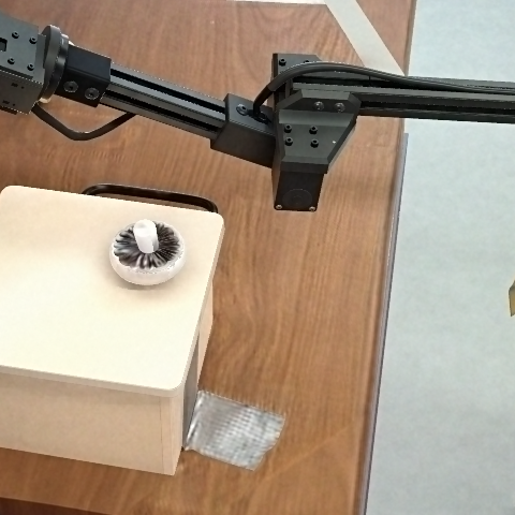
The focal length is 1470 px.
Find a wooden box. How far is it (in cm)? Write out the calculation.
Pixel: (88, 335)
Endpoints: (55, 455), (98, 196)
Span in the image = √((98 − 55)² + (455 − 196)²) = 263 px
True span ≈ 17.3 cm
Distance from the camera = focal length × true span / span in the image = 1470 × 17.3 / 263 = 96.7 cm
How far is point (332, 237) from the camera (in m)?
1.11
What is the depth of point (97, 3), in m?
1.28
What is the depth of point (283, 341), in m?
1.04
